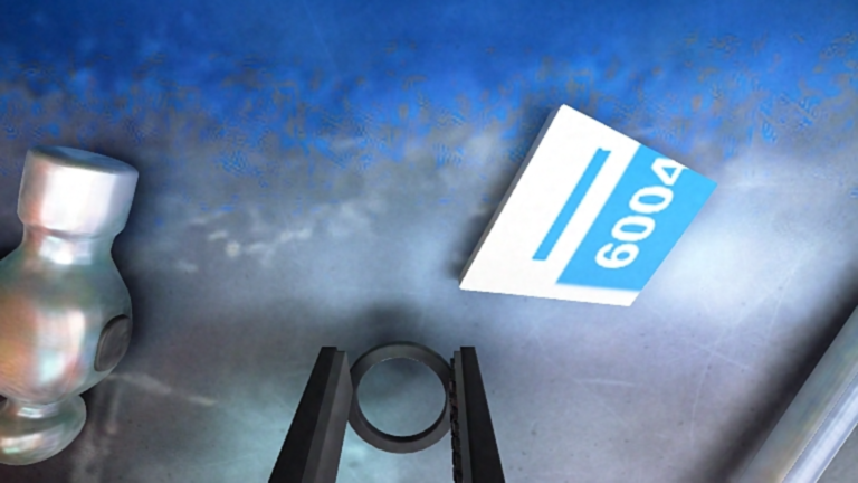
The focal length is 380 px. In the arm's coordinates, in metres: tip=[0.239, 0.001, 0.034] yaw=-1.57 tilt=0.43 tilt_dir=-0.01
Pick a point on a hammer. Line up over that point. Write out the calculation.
Hammer: pixel (92, 199)
Going straight down, the gripper lands at: (404, 337)
Gap right in the image ≈ -0.094 m
Gap up in the image ≈ 0.055 m
Image right, in the arm's axes = (cos(yaw), sin(yaw)) = (cos(-1.57), sin(-1.57)) = (0.001, -1.000)
Image up, in the arm's axes = (-sin(yaw), cos(yaw)) = (1.000, 0.001)
Move = gap right * image right + gap up * image up = -0.094 * (0.001, -1.000) + 0.055 * (1.000, 0.001) = (0.055, 0.094) m
New position = tip + move = (0.239, 0.001) + (0.055, 0.094) = (0.294, 0.095) m
Distance to move = sqrt(0.055^2 + 0.094^2) = 0.109 m
Lined up before moving (within 0.02 m)? 0.109 >= 0.02, so no
